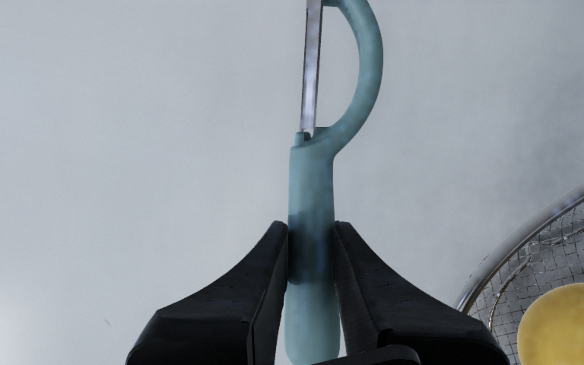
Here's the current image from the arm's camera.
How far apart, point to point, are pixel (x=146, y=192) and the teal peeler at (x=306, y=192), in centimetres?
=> 14.7 cm
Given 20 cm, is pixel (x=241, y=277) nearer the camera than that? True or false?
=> true
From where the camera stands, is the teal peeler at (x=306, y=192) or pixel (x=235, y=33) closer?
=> the teal peeler at (x=306, y=192)
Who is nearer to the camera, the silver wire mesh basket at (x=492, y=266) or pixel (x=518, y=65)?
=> the silver wire mesh basket at (x=492, y=266)
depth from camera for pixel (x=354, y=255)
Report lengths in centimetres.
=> 9.2 cm
